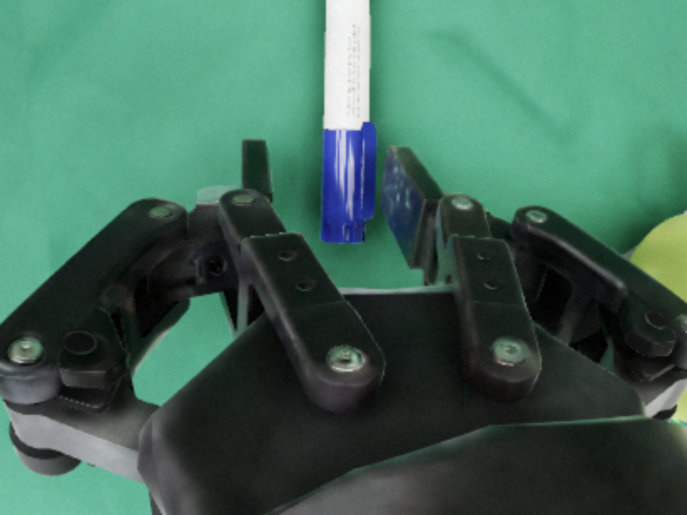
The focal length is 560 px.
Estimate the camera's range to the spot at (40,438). 7.7 cm
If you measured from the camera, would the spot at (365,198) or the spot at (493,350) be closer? the spot at (493,350)
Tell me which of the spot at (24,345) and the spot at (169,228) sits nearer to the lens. the spot at (24,345)
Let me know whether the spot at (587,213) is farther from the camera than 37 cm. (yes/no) no
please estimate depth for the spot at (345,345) 8.0 cm
